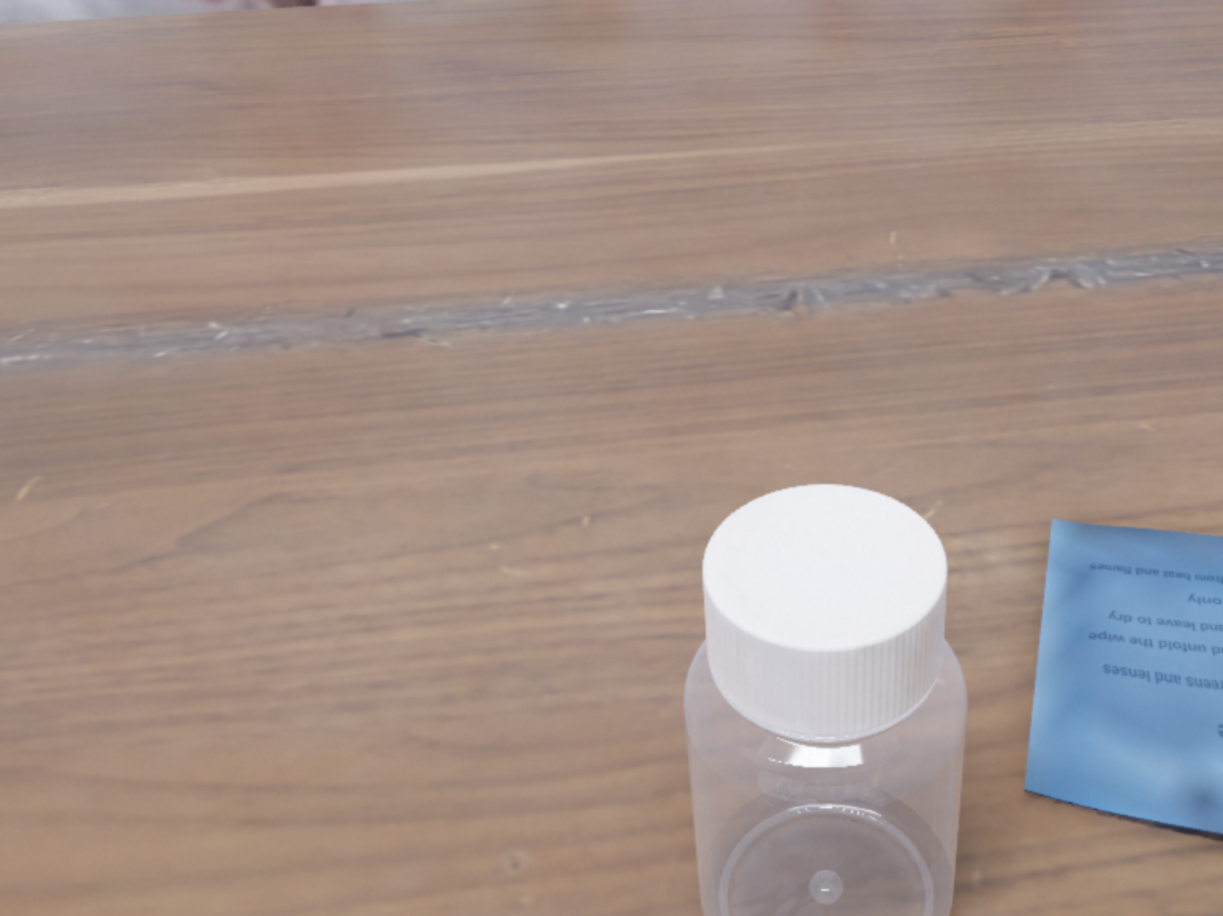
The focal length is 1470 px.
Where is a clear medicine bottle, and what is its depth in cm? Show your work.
Position in the image: (844, 828)
Edge pixels: (691, 799), (959, 799)
Apparent span = 959 - 691 = 268 px
Actual span: about 4.3 cm
Depth = focal length * actual span / apparent span = 1470 * 4.3 / 268 = 23.6 cm
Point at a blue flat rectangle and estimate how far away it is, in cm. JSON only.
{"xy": [1157, 731], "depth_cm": 29.1}
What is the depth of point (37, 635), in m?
0.325
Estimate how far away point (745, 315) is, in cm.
42.9
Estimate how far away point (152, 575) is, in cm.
34.1
